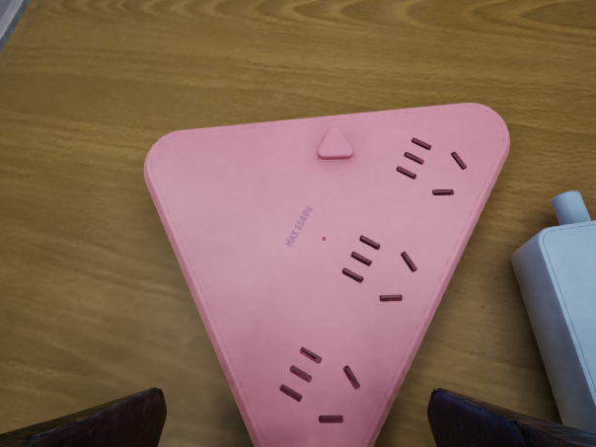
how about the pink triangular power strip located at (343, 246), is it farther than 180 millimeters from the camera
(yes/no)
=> no
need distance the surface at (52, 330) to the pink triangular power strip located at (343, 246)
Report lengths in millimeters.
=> approx. 146 millimeters
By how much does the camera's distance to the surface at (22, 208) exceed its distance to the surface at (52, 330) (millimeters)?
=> approx. 27 millimeters
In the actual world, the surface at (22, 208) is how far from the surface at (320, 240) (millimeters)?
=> approx. 174 millimeters
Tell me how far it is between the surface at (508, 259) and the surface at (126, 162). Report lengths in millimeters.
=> approx. 189 millimeters
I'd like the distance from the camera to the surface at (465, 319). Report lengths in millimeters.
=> approx. 155 millimeters
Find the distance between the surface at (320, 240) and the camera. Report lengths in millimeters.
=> approx. 133 millimeters
